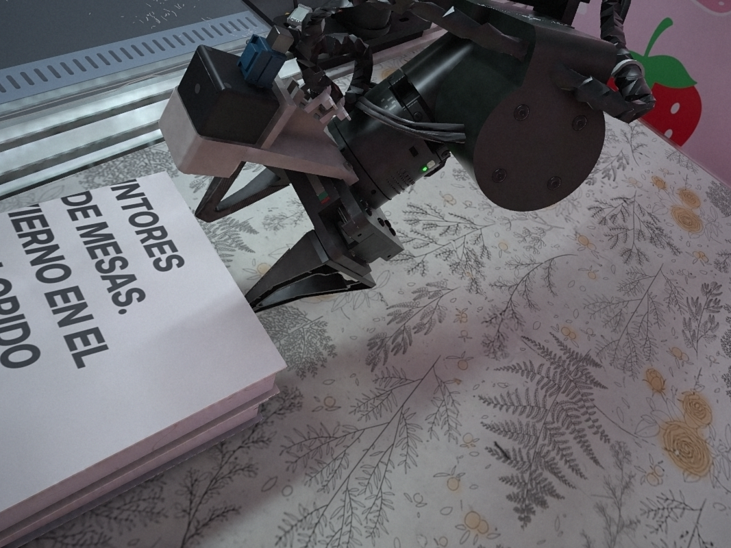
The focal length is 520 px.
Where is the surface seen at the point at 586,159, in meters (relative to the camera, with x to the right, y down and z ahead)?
(0.093, -0.048, 0.219)

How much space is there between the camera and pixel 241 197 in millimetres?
347

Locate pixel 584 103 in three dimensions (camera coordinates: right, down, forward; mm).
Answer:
(86, -67, 204)

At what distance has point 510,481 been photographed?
35.0cm

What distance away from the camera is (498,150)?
210mm

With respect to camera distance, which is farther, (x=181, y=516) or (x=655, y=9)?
(x=655, y=9)

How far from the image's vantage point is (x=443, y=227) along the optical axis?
0.469 m

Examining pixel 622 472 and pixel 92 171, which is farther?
pixel 92 171

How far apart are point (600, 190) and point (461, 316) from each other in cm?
25.8

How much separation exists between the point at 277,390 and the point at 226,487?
6.3 centimetres

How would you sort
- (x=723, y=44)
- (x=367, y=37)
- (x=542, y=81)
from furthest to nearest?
(x=723, y=44)
(x=367, y=37)
(x=542, y=81)

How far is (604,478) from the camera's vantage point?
14.49 inches

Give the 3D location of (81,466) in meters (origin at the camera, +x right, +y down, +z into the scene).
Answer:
(-0.123, 0.083, 0.231)

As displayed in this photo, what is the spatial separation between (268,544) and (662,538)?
265 mm

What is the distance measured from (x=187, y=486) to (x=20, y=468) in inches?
3.83

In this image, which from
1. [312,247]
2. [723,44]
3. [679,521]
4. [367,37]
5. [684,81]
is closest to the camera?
[312,247]

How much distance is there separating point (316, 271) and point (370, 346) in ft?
0.394

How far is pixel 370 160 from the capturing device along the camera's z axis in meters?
0.280

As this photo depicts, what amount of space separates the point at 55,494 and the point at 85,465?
0.096 ft

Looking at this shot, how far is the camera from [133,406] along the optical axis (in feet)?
0.820

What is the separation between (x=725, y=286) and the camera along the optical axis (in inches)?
20.44

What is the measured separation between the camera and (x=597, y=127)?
211mm
